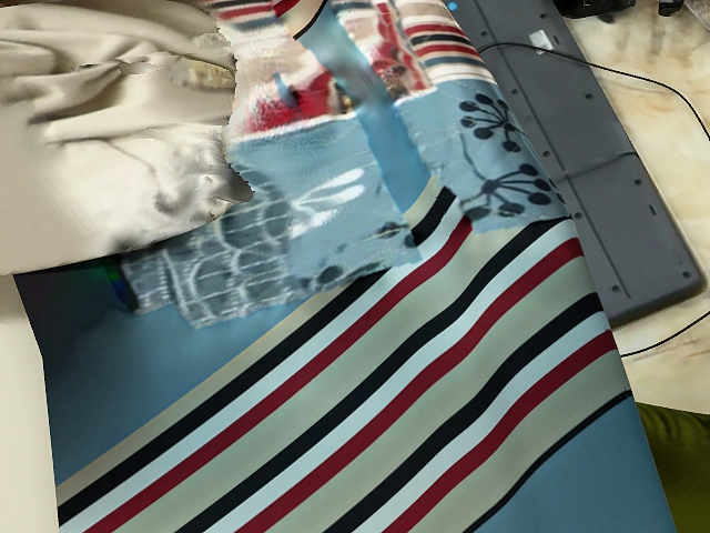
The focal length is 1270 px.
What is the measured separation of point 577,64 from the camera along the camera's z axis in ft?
4.296

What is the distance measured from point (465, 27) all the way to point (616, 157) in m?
0.221

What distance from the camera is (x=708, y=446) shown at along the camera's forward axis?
1030 mm

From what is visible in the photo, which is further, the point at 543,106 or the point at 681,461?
the point at 543,106

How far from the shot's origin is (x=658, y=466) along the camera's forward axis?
102.1 centimetres

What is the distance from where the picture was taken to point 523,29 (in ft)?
4.384

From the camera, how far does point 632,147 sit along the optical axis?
4.136 ft

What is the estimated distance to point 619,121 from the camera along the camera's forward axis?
4.184ft

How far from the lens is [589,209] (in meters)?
1.239

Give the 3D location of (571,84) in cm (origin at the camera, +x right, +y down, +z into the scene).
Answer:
(22.2, -18.6, 130.0)

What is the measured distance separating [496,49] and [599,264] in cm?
26.8

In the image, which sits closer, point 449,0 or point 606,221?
point 606,221

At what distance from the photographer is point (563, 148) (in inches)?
50.02

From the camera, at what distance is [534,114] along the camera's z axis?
1.291 m

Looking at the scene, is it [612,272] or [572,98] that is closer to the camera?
[612,272]

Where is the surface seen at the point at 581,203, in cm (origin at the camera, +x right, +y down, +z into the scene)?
(22.2, -6.1, 124.2)

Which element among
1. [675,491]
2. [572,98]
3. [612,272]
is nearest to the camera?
[675,491]

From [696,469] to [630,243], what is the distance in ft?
0.892

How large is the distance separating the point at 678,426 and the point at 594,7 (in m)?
0.497

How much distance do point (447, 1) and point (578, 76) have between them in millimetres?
169

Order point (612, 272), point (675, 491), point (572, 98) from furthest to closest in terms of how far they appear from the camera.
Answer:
point (572, 98)
point (612, 272)
point (675, 491)

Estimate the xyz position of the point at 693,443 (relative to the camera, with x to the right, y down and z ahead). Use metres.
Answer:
(0.276, 0.144, 1.033)

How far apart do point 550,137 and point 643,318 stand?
211mm
